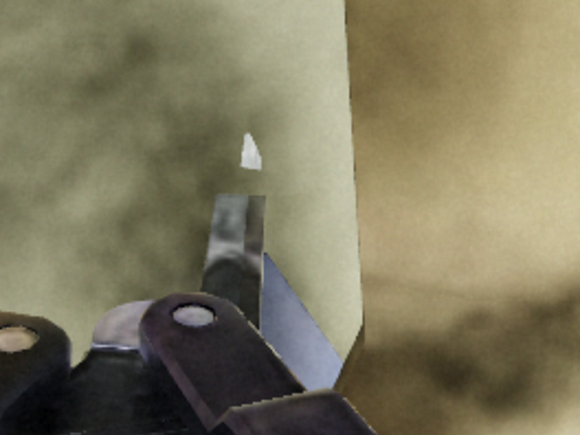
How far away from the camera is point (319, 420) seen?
9.7 cm

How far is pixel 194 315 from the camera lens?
0.120 metres

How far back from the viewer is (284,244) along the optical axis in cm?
40.9

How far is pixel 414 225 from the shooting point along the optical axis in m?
0.158

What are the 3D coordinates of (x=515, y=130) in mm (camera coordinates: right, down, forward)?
(30, -12, 151)

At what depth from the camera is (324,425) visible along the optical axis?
0.097m

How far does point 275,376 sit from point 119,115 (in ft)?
0.910

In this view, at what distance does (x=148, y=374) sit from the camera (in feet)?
0.391

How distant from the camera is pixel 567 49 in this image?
147mm

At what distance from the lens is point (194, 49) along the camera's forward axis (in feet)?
1.267

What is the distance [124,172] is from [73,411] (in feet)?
0.893

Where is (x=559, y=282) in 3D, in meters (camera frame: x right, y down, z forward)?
(0.038, 0.009, 0.160)

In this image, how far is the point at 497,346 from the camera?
164 millimetres

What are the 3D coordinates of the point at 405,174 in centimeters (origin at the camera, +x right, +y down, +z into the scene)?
(1.6, -0.6, 15.6)
